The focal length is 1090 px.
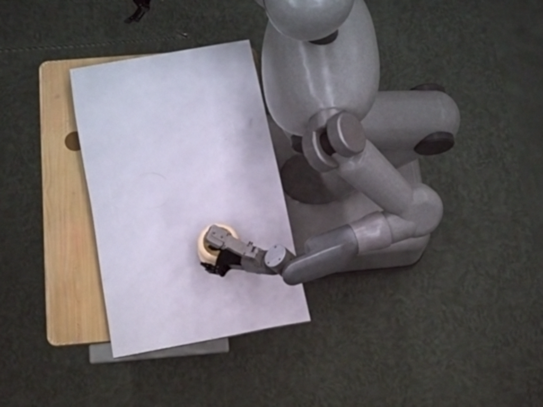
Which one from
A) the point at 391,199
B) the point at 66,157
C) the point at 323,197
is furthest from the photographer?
the point at 323,197

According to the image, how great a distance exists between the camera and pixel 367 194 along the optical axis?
97.89 inches

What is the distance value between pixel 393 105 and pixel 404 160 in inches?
7.97

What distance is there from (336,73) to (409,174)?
958mm

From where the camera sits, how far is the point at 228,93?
9.623 ft

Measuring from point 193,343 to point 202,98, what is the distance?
2.167ft

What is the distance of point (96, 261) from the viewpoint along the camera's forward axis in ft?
9.21

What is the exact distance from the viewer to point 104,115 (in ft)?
9.52

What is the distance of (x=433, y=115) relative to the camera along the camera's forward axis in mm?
2872

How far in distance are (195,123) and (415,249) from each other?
2.578ft

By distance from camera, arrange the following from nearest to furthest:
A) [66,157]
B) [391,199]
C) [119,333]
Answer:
1. [391,199]
2. [119,333]
3. [66,157]

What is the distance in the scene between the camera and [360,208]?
3241 millimetres

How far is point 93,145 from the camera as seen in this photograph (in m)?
2.87

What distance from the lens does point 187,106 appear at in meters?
2.92

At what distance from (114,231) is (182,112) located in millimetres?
373

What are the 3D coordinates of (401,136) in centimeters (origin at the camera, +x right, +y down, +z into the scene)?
(34.0, -17.5, 287.1)

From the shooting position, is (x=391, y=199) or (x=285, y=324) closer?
(x=391, y=199)

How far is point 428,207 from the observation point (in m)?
2.53

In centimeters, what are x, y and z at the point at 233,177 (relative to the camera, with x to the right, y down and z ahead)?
(-10.1, -6.9, 286.1)

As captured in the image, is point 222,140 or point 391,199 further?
point 222,140

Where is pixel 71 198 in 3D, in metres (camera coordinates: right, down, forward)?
(-0.524, -0.012, 2.863)

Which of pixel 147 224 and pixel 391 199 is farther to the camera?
pixel 147 224

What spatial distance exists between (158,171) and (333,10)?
33.23 inches
